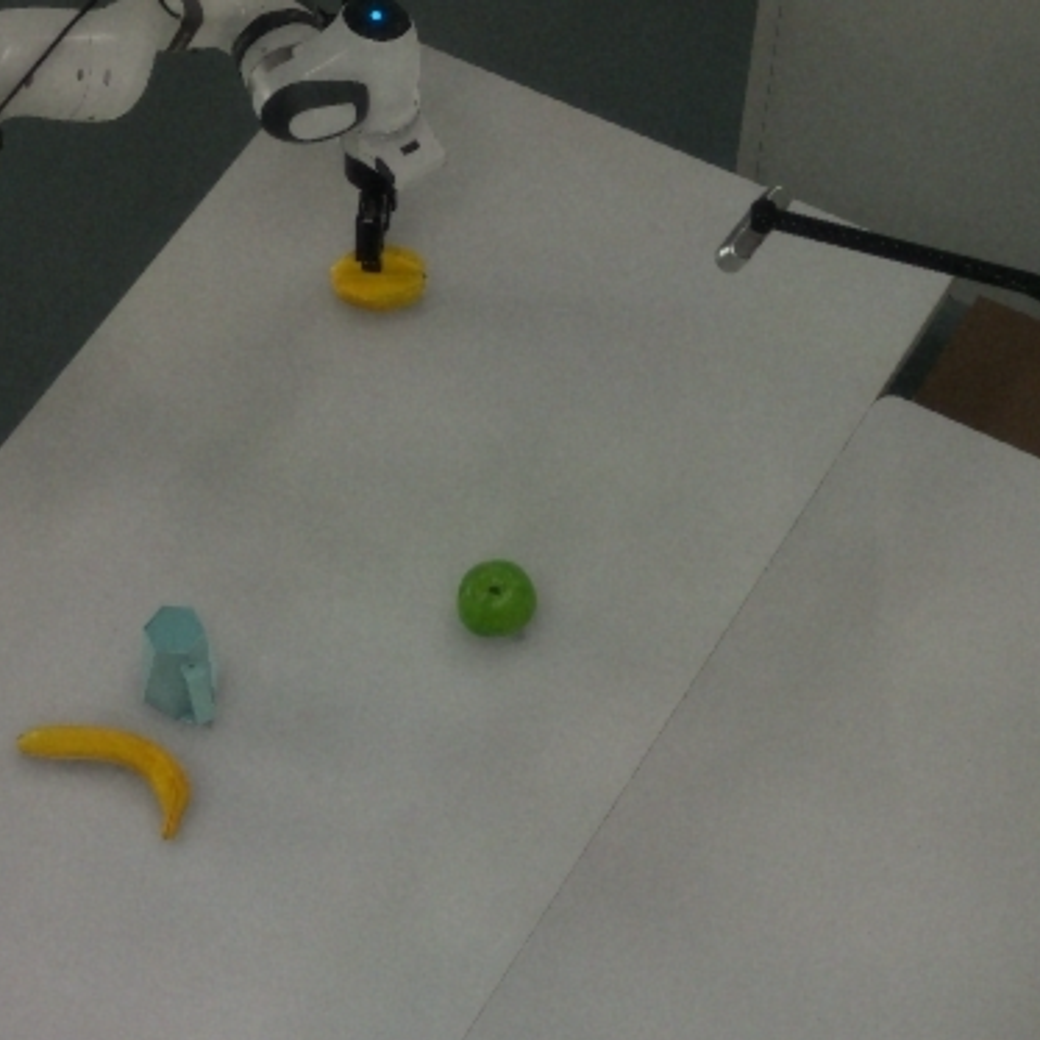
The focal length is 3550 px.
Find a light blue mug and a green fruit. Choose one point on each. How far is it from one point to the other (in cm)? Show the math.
Light blue mug: at (173, 635), depth: about 361.5 cm
Green fruit: at (499, 593), depth: about 368.2 cm
Gap in the image plane: about 33.6 cm
Depth gap = 368.2 - 361.5 = 6.7 cm
Total distance = sqrt(gap in the image plane^2 + depth gap^2) = sqrt(33.6^2 + 6.7^2) = 34.3 cm
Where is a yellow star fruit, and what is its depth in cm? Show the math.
Location: (396, 287)
Opposite edges: (331, 278), (425, 278)
Size in pixels = 425 - 331 = 94 px
Actual size: about 10.7 cm
Distance = focal length * actual size / size in pixels = 3550 * 10.7 / 94 = 404.1 cm
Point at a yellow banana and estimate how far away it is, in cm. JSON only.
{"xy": [82, 746], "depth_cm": 362.4}
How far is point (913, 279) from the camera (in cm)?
401.7
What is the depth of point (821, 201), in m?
4.864
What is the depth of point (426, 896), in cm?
355.0
